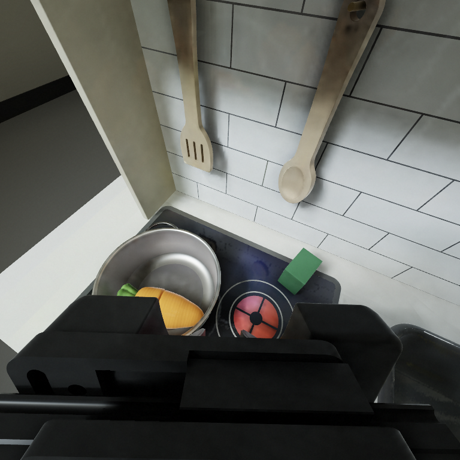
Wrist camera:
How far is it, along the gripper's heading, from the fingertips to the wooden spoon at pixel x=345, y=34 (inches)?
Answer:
1.5 inches
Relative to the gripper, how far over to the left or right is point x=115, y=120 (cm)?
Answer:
left 10.7 centimeters
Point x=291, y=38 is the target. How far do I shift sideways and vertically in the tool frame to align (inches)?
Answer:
right 1.9 inches and up 7.7 inches
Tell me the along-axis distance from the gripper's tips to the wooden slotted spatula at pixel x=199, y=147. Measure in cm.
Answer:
13.3 centimeters
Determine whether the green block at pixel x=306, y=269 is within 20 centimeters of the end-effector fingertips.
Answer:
yep
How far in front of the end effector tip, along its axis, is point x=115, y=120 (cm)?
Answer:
11.8 centimeters
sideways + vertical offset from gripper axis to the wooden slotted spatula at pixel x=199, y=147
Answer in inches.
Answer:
left 1.1 inches and up 4.9 inches
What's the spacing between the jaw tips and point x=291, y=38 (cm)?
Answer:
21.5 centimeters
